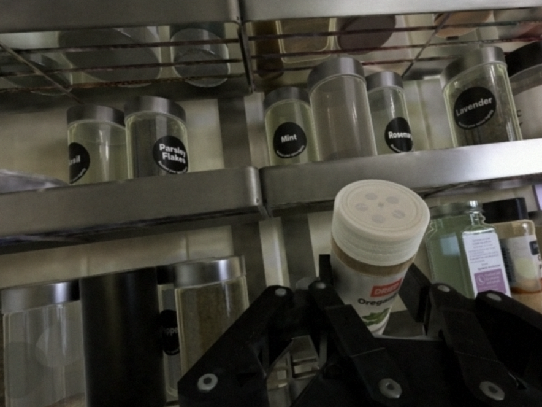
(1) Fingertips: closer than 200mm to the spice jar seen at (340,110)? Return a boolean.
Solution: True
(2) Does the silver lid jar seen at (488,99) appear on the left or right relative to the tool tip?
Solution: My answer: right.
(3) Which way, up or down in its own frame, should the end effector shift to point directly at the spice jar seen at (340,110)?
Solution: Move up.
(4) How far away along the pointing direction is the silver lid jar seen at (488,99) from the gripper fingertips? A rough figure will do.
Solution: Approx. 2in.
